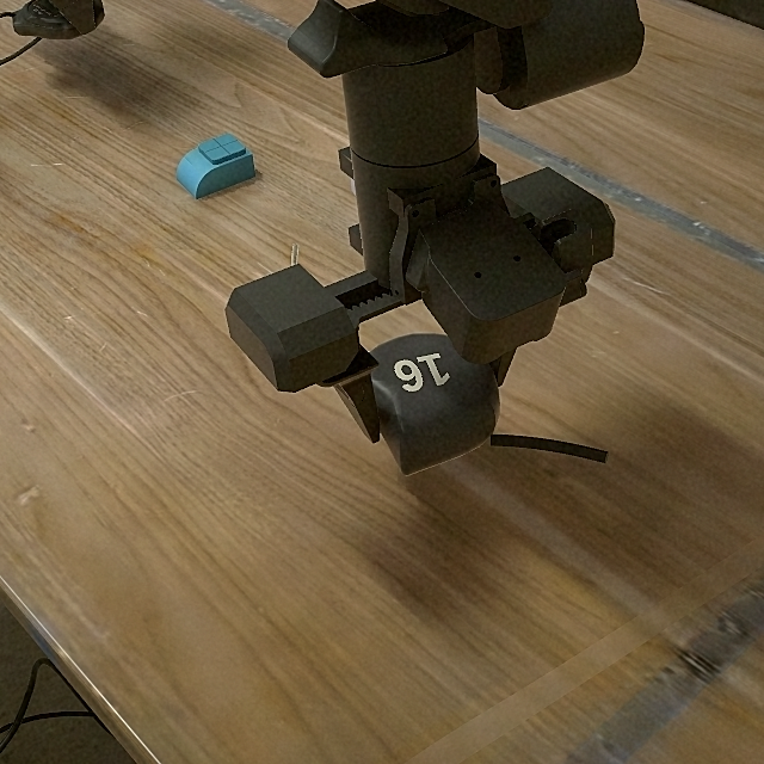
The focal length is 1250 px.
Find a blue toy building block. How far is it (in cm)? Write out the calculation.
Location: (222, 167)
Edges: (176, 179), (249, 151)
Apparent size = sqrt((249 - 176)^2 + (179 - 151)^2) = 78 px
True size ≈ 5.7 cm
Distance from the camera = focal length * true size / apparent size = 1250 * 5.7 / 78 = 91.3 cm
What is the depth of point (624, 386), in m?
0.711
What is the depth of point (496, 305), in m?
0.516
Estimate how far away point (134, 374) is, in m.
0.742
